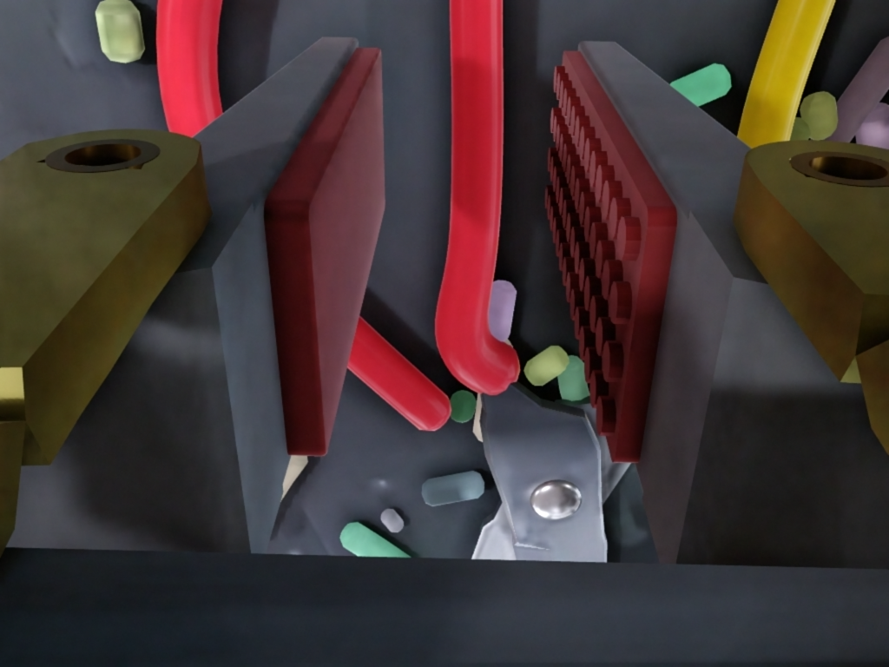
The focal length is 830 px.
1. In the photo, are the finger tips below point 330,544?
no
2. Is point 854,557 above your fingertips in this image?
no
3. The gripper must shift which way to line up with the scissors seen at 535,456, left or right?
right
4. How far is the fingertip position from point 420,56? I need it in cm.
4.4
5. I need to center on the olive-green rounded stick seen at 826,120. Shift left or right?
right
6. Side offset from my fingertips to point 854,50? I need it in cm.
right by 6.6
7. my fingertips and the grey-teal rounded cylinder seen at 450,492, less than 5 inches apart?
yes
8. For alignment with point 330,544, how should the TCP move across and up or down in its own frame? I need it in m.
left by 0.031, down by 0.112
